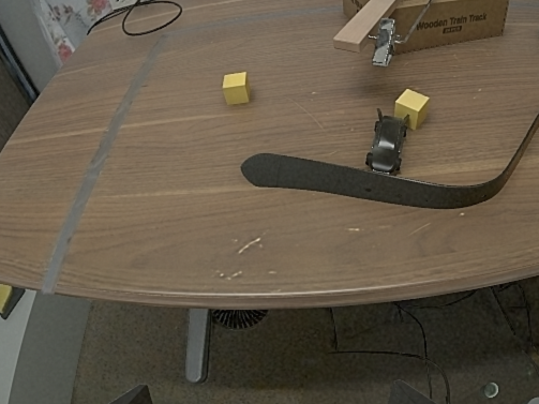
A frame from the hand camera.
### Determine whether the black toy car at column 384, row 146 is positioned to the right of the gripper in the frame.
Yes

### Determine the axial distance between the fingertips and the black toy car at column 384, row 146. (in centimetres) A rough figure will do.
Roughly 21 centimetres

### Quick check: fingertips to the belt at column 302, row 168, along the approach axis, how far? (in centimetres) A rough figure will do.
Roughly 21 centimetres

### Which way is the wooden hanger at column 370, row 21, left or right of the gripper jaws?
Right

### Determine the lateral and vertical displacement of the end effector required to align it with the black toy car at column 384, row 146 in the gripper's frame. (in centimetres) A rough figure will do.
10 centimetres to the right, then 7 centimetres up

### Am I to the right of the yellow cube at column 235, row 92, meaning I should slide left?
Yes

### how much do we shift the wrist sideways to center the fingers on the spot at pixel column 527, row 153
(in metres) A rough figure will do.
0.25 metres to the right

